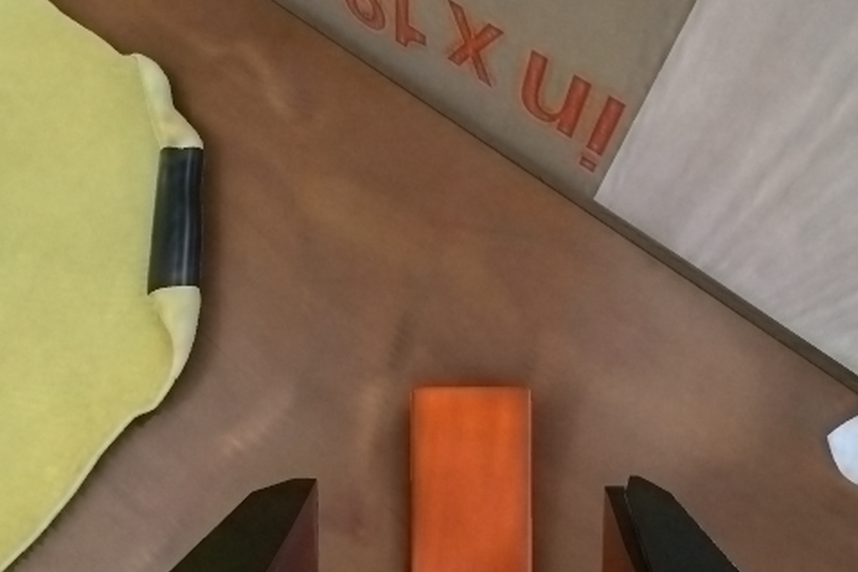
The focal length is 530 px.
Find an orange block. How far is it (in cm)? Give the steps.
Location: (479, 538)
Edge pixels: (412, 516), (530, 515)
Size in the image = √((530 − 412)² + (516 − 515)²) = 118 px
Real size ≈ 2.9 cm
Distance from the camera = focal length × real size / size in the image = 530 × 2.9 / 118 = 13.0 cm
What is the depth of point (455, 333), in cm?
16.1
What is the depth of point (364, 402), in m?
0.15
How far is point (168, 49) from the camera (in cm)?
20.5
